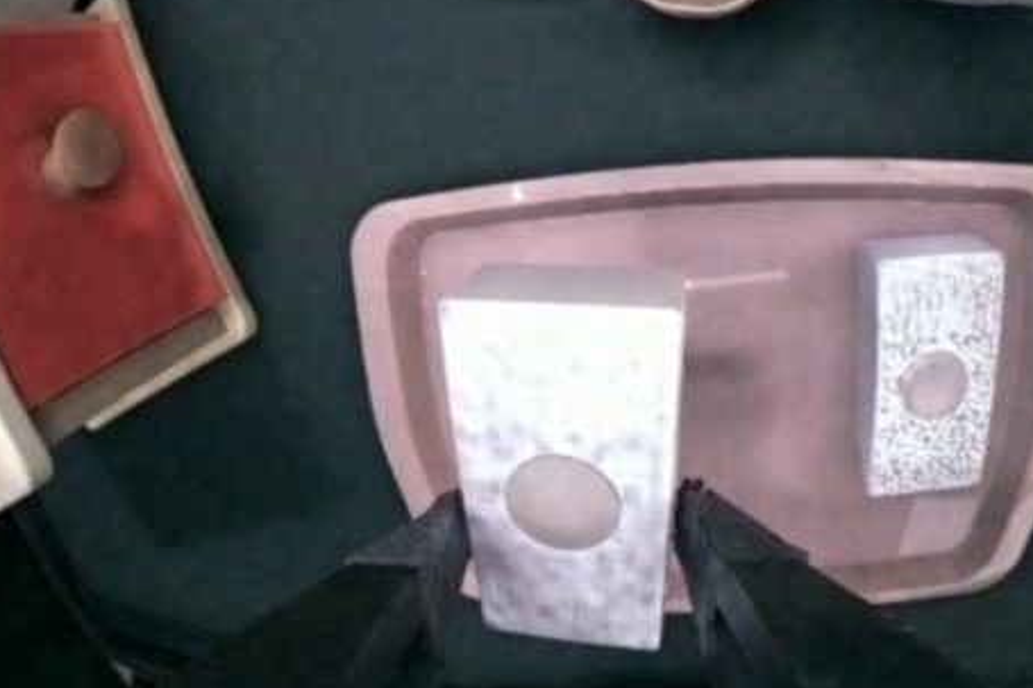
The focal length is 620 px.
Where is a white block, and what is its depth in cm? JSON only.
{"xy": [568, 405], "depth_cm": 9.3}
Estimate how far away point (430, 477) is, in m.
0.204
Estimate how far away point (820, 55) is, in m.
0.144
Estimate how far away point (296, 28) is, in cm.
16.3
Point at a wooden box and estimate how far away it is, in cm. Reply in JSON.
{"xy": [1, 250], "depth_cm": 10.9}
